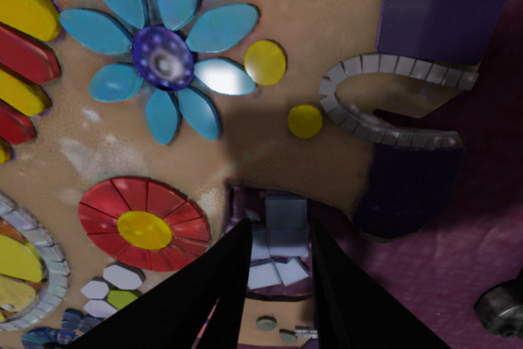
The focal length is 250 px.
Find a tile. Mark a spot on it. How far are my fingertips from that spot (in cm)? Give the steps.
Where the fingertips would meet: at (281, 228), depth ≈ 11.2 cm
Tile: at (280, 205), depth ≈ 11.4 cm
Forward = object depth - fingertip depth = 11.4 - 11.2 = 0.2 cm
Right of the fingertips ≈ -0.1 cm
Down from the fingertips ≈ -1.0 cm
Distance = √(forward² + right² + down²) = √(0.2² + (-0.1)² + (-1.0)²) = 1.0 cm
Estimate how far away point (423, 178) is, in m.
0.10
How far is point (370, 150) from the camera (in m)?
0.10
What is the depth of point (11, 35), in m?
0.08
